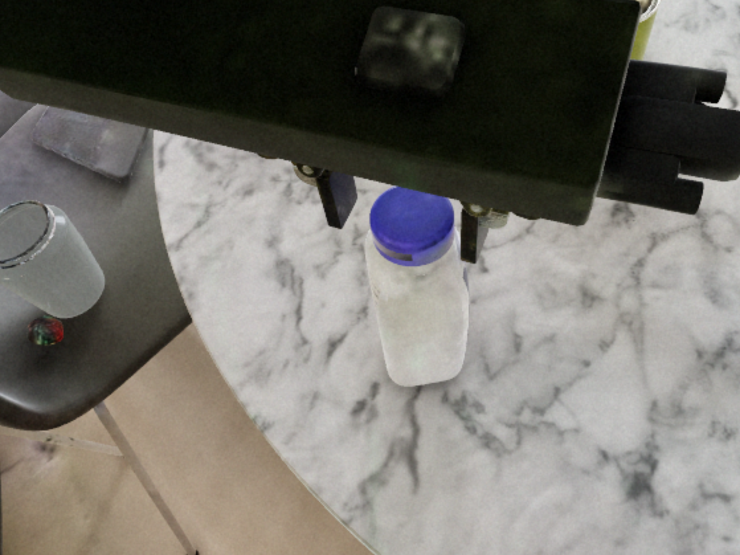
Please tell me the depth of the spot at pixel (693, 518) as seen from the camera. 14.1in
the camera and the white bottle at (422, 354) less than 20in apart? yes
The jar at (50, 268) is less than 20in from camera, true? no
From the camera, how far is the spot at pixel (413, 514)? 14.7in
Nearer to camera: the spot at pixel (418, 448), or the spot at pixel (242, 195)? the spot at pixel (418, 448)
What's the camera's distance to the spot at pixel (739, 440)? 14.8in
The spot at pixel (732, 534) — depth? 13.9in
